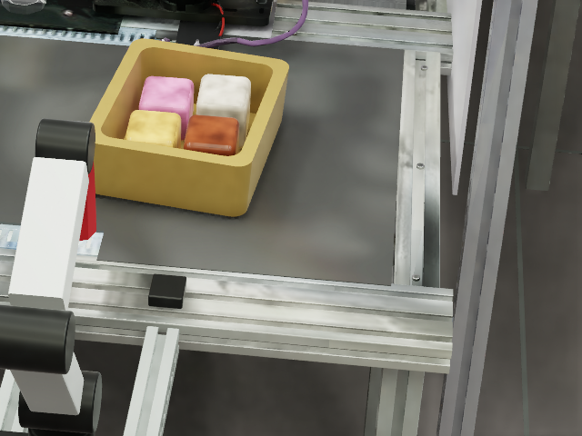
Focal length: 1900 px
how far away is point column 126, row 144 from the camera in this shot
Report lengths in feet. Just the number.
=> 6.1
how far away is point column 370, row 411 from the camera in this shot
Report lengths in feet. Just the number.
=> 8.3
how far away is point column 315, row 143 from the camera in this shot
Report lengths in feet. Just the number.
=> 6.5
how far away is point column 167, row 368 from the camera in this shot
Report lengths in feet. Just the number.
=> 5.6
